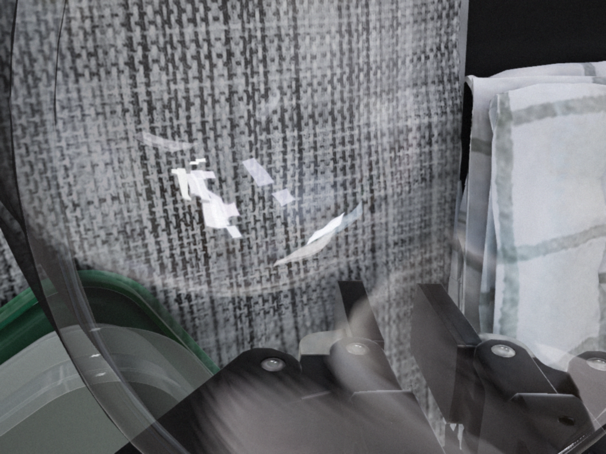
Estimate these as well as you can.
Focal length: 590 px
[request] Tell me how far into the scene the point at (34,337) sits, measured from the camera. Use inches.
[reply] 5.4 inches.
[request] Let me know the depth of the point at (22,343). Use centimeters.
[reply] 13.5 centimeters.
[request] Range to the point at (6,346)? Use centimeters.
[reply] 13.4 centimeters.
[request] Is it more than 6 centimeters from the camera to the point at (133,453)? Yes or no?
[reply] Yes.
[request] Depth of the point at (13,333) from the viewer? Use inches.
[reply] 5.3 inches.
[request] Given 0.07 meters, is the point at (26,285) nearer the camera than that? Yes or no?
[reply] No.
